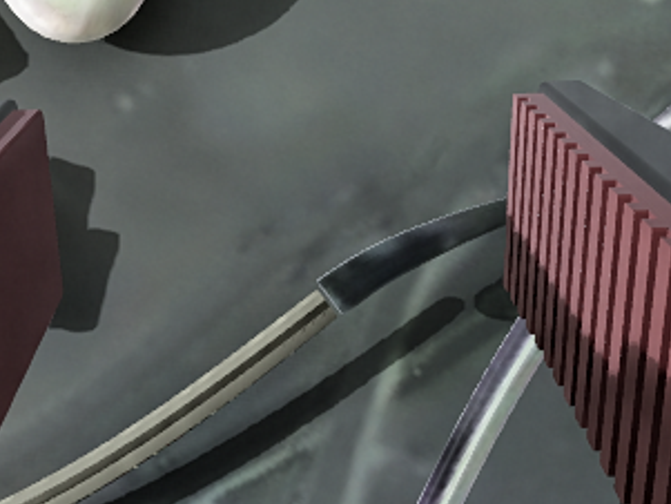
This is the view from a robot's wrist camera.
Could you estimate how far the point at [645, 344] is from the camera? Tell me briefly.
Approximately 0.080 m.
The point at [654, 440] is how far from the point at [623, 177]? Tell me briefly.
Around 0.022 m, point to point.
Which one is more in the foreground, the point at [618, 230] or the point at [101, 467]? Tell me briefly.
Looks like the point at [618, 230].
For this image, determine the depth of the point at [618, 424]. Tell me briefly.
Roughly 0.087 m from the viewpoint.
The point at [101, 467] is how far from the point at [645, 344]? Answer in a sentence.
I'd say 0.132 m.
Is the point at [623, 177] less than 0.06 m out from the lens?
Nope.
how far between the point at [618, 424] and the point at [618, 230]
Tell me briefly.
Best guess: 0.015 m.
